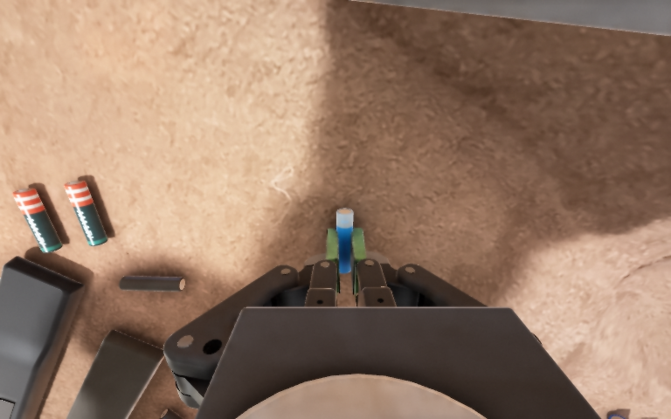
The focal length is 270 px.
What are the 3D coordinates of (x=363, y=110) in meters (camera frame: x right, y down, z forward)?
(0.017, -0.058, 0.157)

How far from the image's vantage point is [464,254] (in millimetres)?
197

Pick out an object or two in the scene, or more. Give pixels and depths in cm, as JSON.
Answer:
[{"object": "remote control", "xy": [102, 382], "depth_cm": 22.8}]

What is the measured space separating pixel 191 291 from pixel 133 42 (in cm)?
16.7

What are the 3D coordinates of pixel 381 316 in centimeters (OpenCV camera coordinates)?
(0.8, 1.8, 4.5)

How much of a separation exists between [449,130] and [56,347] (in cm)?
34.4

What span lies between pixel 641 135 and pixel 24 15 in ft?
1.039

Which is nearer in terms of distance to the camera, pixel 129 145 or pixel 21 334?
pixel 129 145

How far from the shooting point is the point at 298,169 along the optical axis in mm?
171

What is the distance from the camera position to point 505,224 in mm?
187

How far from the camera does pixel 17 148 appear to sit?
166 mm

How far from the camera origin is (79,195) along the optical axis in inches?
6.61

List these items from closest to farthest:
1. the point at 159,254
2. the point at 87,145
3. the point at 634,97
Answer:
the point at 634,97, the point at 87,145, the point at 159,254

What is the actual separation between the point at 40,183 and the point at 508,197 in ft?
1.003

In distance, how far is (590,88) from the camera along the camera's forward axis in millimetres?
126

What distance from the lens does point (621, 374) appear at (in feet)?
0.682

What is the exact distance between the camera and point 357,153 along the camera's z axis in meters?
0.167

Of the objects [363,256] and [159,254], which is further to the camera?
[159,254]
